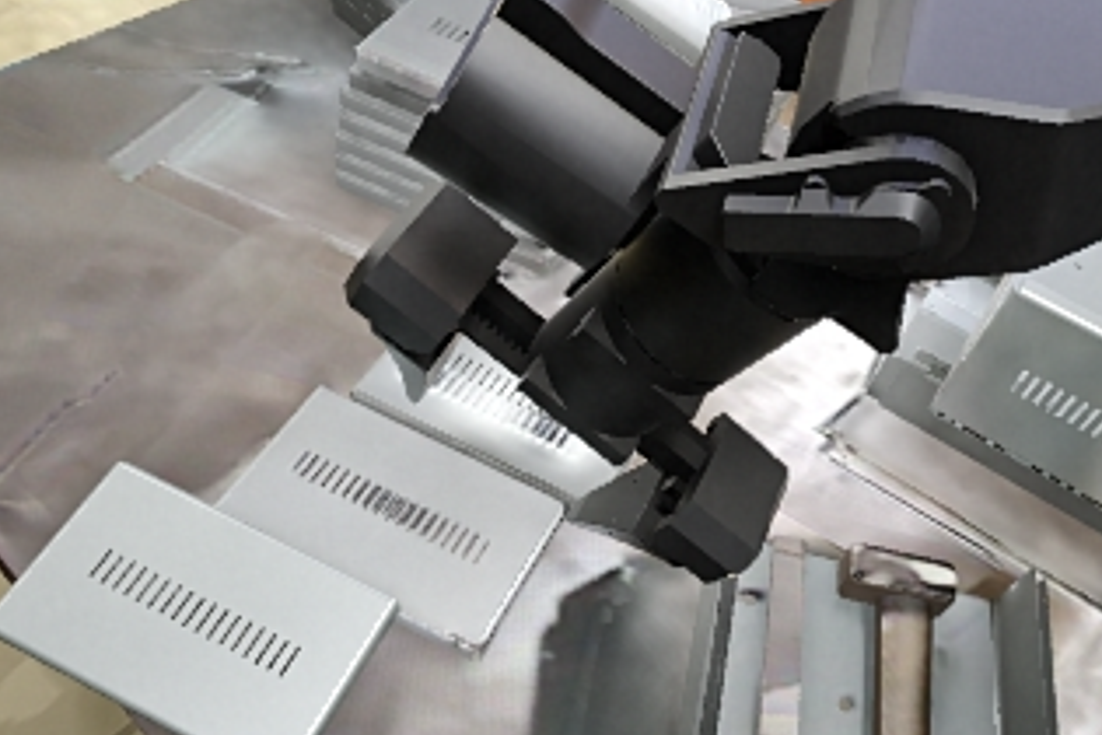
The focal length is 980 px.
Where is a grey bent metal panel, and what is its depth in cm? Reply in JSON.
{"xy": [1033, 334], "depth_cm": 51.4}
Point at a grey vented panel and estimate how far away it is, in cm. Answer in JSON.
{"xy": [208, 554], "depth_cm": 50.5}
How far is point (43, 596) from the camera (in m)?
0.486
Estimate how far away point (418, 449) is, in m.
0.573
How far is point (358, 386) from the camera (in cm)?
59.1
